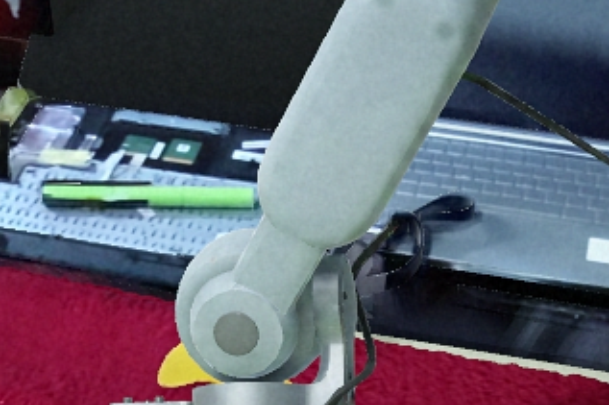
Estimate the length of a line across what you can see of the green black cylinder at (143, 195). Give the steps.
Physical size ≈ 19.4 cm
Edge pixels: (42, 195), (253, 197)
Apparent size = √((253 − 42)² + (197 − 195)²) = 211 px
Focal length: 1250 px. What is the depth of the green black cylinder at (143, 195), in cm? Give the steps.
Depth = focal length × physical size / apparent size = 1250 × 19.4 / 211 = 114.9 cm
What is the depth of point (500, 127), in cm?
119.9
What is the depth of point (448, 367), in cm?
100.6
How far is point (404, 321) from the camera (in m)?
1.042
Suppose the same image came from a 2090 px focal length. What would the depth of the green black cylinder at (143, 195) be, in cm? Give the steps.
Depth = focal length × physical size / apparent size = 2090 × 19.4 / 211 = 192.2 cm
